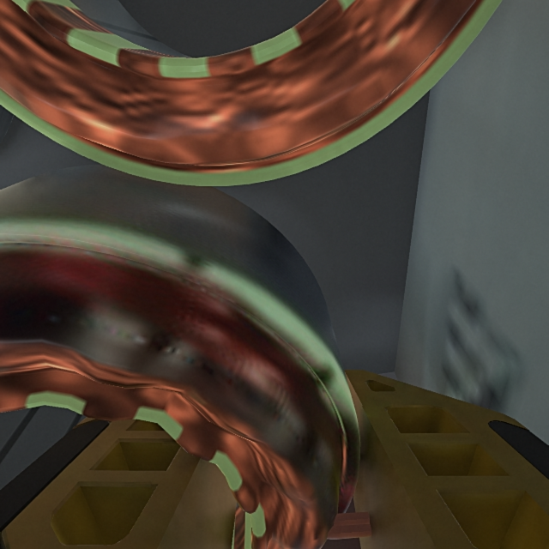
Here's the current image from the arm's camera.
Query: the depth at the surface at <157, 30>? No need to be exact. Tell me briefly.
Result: Approximately 4 in.
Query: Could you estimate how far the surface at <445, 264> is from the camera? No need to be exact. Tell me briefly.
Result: The depth is 4 in.
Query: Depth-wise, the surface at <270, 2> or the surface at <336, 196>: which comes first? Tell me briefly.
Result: The surface at <270, 2>, I think.
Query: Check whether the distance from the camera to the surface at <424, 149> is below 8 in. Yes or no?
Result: Yes.
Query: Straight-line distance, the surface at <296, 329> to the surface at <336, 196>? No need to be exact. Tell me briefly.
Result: I'd say 3 in.
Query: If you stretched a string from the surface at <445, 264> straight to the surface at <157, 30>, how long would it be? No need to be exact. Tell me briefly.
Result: Approximately 4 in.
